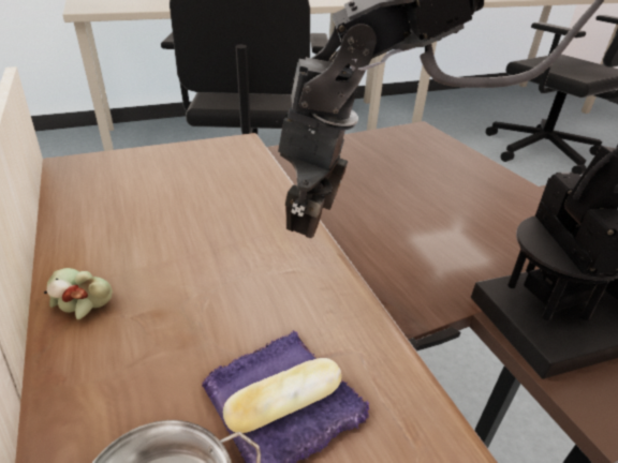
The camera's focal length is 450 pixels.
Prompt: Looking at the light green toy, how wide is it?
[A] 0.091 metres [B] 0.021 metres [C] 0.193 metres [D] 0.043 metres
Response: D

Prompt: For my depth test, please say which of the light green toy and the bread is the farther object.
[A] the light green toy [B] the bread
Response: A

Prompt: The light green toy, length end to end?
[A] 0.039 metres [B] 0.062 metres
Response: B

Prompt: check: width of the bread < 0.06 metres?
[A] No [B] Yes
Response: B

